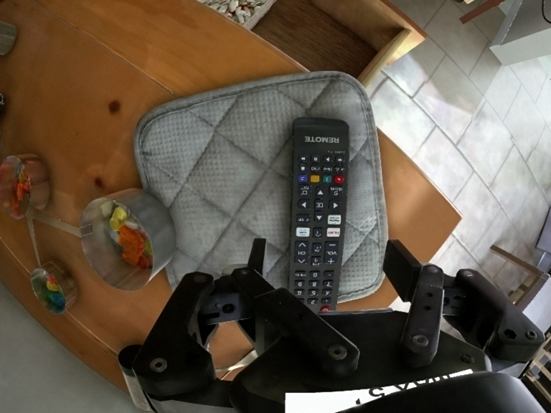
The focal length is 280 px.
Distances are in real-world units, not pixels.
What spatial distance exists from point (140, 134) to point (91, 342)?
0.288m

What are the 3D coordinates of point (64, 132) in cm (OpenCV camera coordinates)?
(-22.3, -7.9, 22.4)

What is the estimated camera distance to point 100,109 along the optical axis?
0.219 metres

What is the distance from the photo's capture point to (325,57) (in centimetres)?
43.6

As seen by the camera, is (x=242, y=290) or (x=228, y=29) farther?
(x=228, y=29)

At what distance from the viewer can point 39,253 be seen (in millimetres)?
255

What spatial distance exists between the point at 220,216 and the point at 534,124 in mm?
1756

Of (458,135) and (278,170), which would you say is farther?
(458,135)

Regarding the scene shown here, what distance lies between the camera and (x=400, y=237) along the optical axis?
0.797 ft

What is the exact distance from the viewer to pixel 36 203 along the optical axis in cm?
21.7

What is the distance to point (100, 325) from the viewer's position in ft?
0.899

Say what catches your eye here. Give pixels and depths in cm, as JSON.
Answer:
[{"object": "orange jelly sweet", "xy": [135, 241], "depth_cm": 23.4}, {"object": "small metal cup", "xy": [61, 272], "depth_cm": 24.4}, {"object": "black remote", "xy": [313, 285], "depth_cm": 21.9}, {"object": "yellow jelly sweet", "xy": [120, 215], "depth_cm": 22.5}, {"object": "largest metal measuring cup", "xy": [162, 221], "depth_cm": 21.3}]

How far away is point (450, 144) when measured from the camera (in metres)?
1.058

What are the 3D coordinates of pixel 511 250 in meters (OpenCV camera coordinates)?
(1.368, 0.256, 1.170)

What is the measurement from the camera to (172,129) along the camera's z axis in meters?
0.211

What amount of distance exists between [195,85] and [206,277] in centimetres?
17.6

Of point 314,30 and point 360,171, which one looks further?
point 314,30

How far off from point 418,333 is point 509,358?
4.2cm
